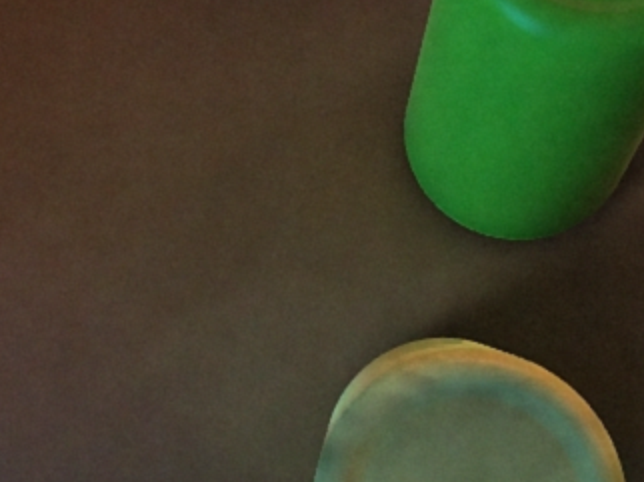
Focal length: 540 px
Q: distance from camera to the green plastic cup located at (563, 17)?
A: ~10.4 centimeters.
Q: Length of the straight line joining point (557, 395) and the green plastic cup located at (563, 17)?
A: ~6.9 centimeters.
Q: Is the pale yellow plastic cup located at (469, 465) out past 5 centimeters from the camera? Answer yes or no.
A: Yes.
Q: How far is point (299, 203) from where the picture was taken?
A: ~19.6 centimeters.
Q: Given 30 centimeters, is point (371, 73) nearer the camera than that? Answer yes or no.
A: Yes.
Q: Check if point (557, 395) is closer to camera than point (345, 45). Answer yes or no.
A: Yes.
